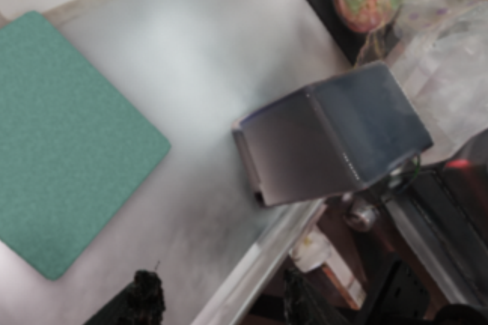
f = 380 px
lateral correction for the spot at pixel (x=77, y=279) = left
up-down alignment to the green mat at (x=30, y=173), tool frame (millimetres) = 73 down
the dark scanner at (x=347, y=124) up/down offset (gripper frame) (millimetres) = 42 down
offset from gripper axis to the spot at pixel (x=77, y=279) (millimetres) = 122 left, 155 down
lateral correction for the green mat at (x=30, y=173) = left
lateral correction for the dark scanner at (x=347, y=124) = right
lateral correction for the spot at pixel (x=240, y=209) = right
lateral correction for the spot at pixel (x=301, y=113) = right
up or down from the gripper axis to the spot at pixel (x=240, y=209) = down
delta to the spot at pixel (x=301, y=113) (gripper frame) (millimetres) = 66 right, 34 down, 251 forward
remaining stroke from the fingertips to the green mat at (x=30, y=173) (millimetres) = 201
